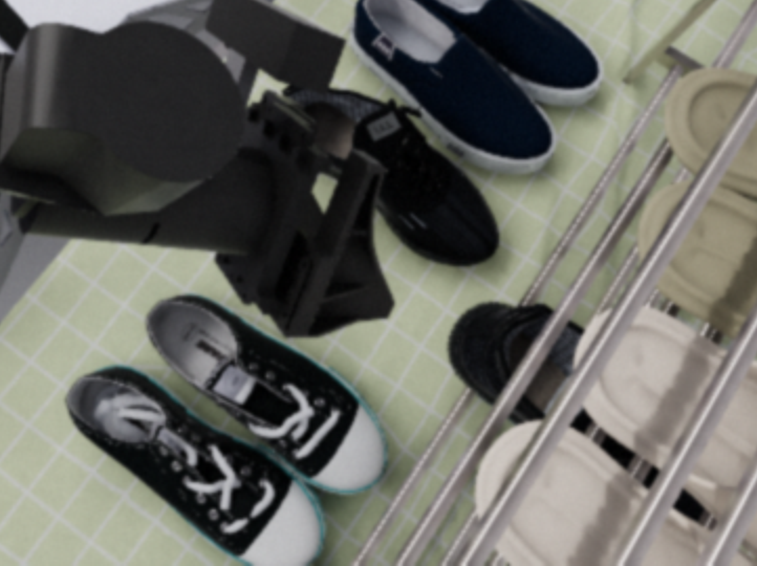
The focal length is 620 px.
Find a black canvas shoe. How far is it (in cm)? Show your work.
Location: (353, 458)
Opposite edges: (169, 297), (381, 477)
Apparent size = √((381 - 169)² + (477 - 297)²) = 278 px
Actual size ≈ 25.2 cm
Depth = focal length × actual size / apparent size = 620 × 25.2 / 278 = 56.2 cm
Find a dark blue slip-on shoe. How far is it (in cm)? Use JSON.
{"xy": [504, 133], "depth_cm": 64.3}
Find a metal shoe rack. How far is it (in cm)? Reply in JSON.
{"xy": [705, 414], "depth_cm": 31.1}
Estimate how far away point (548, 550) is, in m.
0.381
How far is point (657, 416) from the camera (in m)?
0.403
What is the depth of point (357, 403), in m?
0.589
